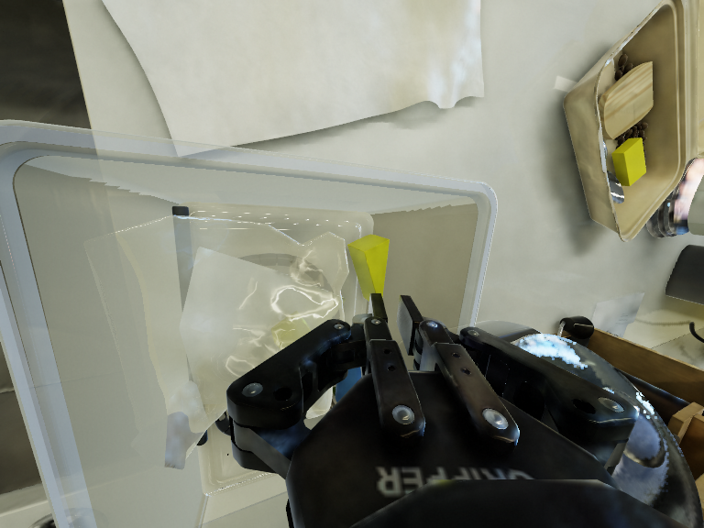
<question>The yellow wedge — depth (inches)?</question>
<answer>~7.9in</answer>
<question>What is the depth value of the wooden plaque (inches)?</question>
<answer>~11.7in</answer>
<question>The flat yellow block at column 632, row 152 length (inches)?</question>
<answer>~2.4in</answer>
